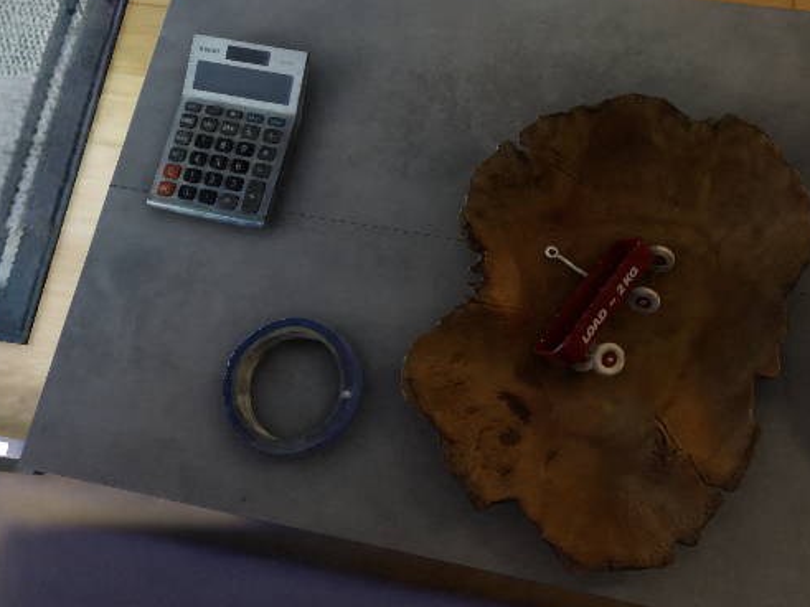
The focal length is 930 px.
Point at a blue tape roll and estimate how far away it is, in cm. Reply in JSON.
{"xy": [312, 330], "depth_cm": 65.7}
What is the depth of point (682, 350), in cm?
62.7
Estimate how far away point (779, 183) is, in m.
0.63
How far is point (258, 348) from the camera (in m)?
0.66
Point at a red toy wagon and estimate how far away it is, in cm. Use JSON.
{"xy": [584, 304], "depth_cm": 63.8}
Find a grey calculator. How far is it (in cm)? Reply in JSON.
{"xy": [231, 124], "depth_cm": 72.1}
